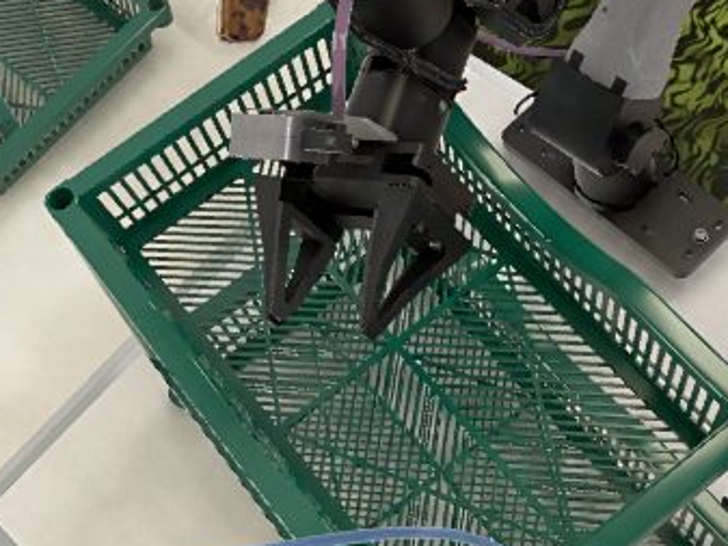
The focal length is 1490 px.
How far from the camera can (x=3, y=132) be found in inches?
51.79

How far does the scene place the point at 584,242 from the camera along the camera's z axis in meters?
0.881

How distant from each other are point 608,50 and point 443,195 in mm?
293

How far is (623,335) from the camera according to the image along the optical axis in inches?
34.30

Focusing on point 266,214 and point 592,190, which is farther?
point 592,190

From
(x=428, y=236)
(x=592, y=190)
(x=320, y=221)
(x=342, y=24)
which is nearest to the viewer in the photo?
(x=342, y=24)

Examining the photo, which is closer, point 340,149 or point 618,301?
point 340,149

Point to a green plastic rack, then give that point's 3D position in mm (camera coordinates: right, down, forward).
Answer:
[96, 231], at (-167, -26, 933)

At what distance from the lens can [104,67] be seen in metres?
1.283

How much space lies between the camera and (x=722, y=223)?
115.0 cm

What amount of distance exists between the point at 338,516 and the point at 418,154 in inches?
8.94

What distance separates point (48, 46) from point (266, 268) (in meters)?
0.630

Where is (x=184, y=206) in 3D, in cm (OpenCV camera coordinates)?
(-12.0, -4.5, 100.4)

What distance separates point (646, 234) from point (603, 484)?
20.3 centimetres

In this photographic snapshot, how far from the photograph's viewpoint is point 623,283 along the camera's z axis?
848 millimetres

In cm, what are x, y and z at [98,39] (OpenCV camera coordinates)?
(-24.4, -21.5, 136.9)

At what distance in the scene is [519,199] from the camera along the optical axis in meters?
0.911

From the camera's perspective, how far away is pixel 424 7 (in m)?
0.791
